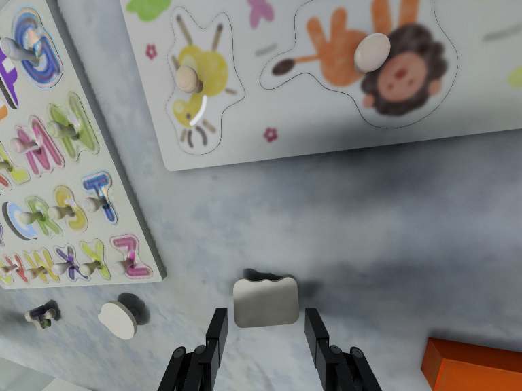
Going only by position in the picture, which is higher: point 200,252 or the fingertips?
point 200,252

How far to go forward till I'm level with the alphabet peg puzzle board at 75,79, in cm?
2.3

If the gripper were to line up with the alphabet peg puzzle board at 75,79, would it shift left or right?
left

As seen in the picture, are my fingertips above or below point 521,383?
above

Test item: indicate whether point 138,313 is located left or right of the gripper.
left

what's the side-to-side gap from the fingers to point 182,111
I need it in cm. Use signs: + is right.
-5.2

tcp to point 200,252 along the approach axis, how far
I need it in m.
0.033

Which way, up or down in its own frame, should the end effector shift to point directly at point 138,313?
down

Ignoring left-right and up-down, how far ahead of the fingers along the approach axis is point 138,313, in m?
0.070

